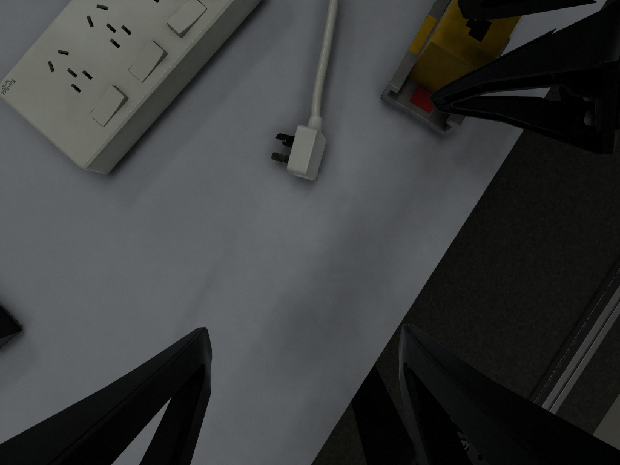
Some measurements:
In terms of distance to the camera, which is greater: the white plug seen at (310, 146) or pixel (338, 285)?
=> Pixel (338, 285) is the more distant one.
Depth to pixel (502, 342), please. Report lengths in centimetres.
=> Estimated at 86.4 cm.
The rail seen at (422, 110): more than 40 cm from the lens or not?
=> no
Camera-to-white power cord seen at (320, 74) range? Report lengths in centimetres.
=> Approximately 20.4 cm.
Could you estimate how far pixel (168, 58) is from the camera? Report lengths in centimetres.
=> I'd say 19.9 cm.
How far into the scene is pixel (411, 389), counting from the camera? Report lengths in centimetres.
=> 8.6 cm from the camera.
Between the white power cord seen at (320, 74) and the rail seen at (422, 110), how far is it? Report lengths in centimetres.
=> Around 8.9 cm, point to point.
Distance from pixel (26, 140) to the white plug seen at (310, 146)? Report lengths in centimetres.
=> Close to 24.5 cm.
